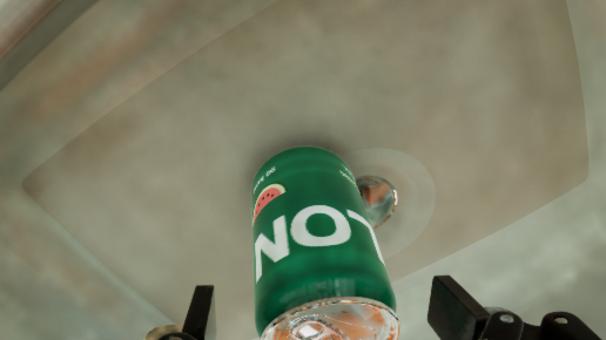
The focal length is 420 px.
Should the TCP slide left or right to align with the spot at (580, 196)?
right
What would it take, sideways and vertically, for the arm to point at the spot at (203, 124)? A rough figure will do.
left: 5 centimetres, up: 6 centimetres
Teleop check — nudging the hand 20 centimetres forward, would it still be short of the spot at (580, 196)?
no
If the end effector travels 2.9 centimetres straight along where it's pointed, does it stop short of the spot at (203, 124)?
yes
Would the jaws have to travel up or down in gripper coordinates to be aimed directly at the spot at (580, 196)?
up
